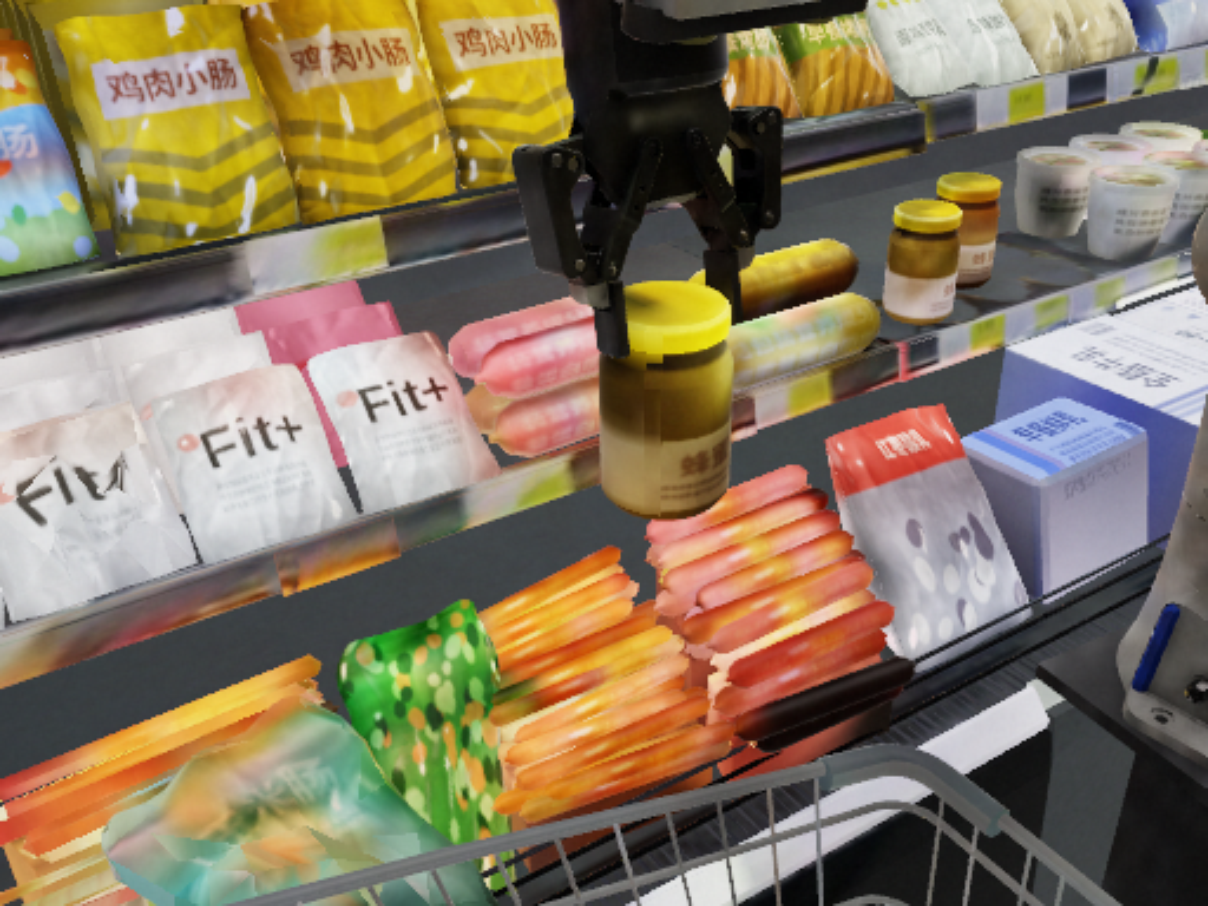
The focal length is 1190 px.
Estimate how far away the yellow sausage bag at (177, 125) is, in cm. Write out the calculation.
Real size ≈ 14.5 cm
Edges: (145, 12), (211, 240)
Size in pixels = √((211 - 145)² + (240 - 12)²) = 237 px
Depth = focal length · real size / size in pixels = 1190 · 14.5 / 237 = 72.8 cm
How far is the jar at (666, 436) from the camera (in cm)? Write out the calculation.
Real size ≈ 12.3 cm
Edges: (666, 281), (666, 521)
Size in pixels = 521 - 281 = 240 px
Depth = focal length · real size / size in pixels = 1190 · 12.3 / 240 = 61.0 cm
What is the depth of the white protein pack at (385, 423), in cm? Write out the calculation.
Real size ≈ 10.5 cm
Edges: (342, 441), (462, 394)
Size in pixels = √((462 - 342)² + (441 - 394)²) = 129 px
Depth = focal length · real size / size in pixels = 1190 · 10.5 / 129 = 96.9 cm
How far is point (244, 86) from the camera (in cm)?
75.1
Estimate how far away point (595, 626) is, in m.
1.06
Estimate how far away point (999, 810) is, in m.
0.65
